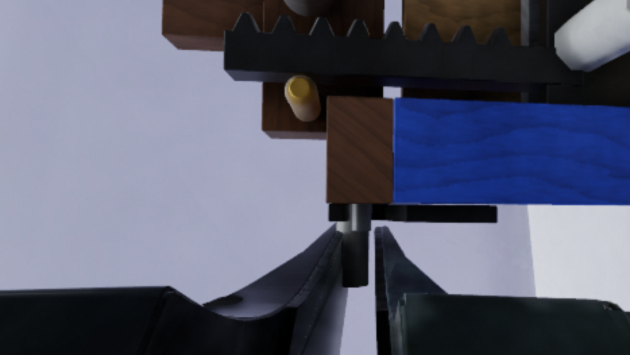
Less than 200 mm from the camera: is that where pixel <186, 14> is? Yes
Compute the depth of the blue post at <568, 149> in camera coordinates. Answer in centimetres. 9.4
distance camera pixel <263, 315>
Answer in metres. 0.061
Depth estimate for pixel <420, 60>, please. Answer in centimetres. 10.3
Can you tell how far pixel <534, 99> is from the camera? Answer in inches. 4.4
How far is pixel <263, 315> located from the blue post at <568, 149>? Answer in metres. 0.083
